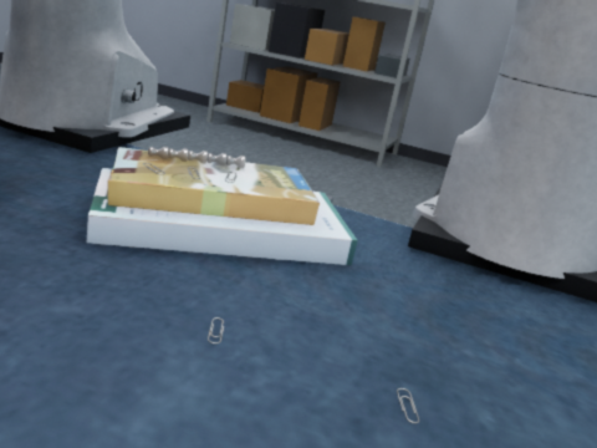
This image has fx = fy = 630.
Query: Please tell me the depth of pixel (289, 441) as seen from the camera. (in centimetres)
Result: 28.2 centimetres
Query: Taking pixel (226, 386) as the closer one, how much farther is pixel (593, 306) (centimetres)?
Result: 18.5 centimetres
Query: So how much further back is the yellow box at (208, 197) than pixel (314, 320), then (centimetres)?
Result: 6.7 centimetres
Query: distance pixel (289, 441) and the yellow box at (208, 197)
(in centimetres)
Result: 22.1 centimetres
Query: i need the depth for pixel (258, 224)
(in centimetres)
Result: 46.6 centimetres
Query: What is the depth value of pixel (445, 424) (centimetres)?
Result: 31.6 centimetres
